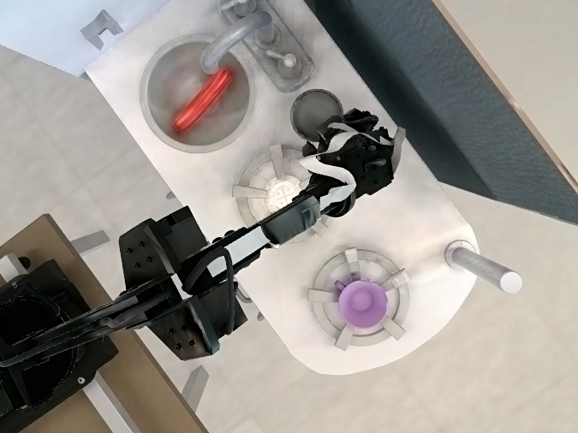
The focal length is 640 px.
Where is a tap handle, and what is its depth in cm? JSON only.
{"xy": [289, 61], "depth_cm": 80.2}
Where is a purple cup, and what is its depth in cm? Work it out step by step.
Pixel: (360, 302)
Edge pixels: (338, 304), (388, 304)
Size in pixels = 388 - 338 = 50 px
Real size ≈ 6.4 cm
Distance = focal length × real size / size in pixels = 640 × 6.4 / 50 = 81.9 cm
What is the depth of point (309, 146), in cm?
78.4
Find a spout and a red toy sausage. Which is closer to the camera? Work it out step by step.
Spout: pixel (207, 65), depth ≈ 73.5 cm
Red toy sausage: pixel (206, 98), depth ≈ 88.6 cm
Depths: 73.5 < 88.6
Answer: spout
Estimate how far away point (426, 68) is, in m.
0.738
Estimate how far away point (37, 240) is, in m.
0.798
